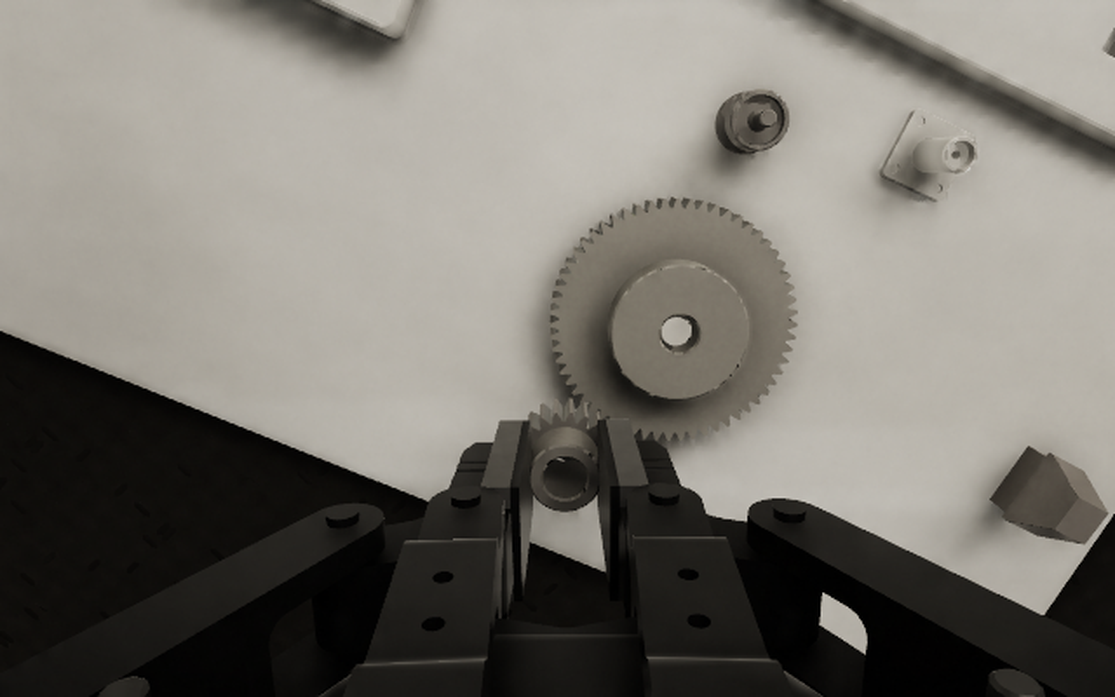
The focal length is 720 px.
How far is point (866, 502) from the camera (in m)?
0.206
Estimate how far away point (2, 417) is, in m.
0.209
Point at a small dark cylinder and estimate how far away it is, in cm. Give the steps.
Pixel: (751, 133)
Edge pixels: (716, 130), (788, 112)
Size in pixels = √((788 − 716)² + (130 − 112)²) = 74 px
Actual size ≈ 1.8 cm
Distance from the camera = focal length × actual size ÷ size in pixels = 720 × 1.8 ÷ 74 = 17.5 cm
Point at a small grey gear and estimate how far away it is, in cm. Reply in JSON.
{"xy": [577, 438], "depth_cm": 15.6}
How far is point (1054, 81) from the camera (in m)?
0.170
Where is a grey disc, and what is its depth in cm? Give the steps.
Pixel: (603, 316)
Edge pixels: (561, 268), (777, 364)
Size in pixels = √((777 − 561)² + (364 − 268)²) = 236 px
Actual size ≈ 6.1 cm
Distance from the camera = focal length × actual size ÷ size in pixels = 720 × 6.1 ÷ 236 = 18.6 cm
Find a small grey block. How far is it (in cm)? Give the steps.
Pixel: (1060, 490)
Edge pixels: (1007, 474), (1099, 525)
Size in pixels = √((1099 − 1007)² + (525 − 474)²) = 105 px
Actual size ≈ 2.6 cm
Distance from the camera = focal length × actual size ÷ size in pixels = 720 × 2.6 ÷ 105 = 17.8 cm
